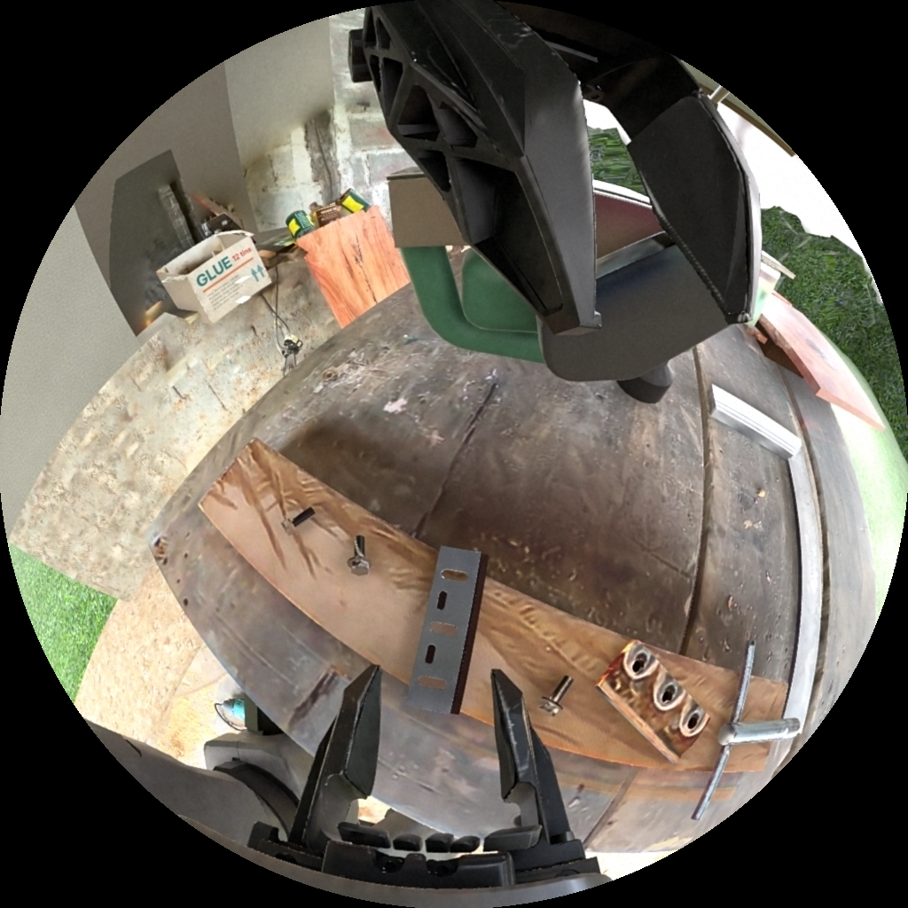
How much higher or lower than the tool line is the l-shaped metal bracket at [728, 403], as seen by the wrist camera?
up by 10.1 cm
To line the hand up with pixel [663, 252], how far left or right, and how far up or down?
right by 10.1 cm; up by 17.2 cm
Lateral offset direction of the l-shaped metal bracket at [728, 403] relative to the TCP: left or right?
right
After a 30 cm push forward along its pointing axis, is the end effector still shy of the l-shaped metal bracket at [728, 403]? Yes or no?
no
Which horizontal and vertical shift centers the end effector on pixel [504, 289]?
right by 3.6 cm; up by 16.0 cm
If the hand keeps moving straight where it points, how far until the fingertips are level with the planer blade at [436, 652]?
1.2 cm
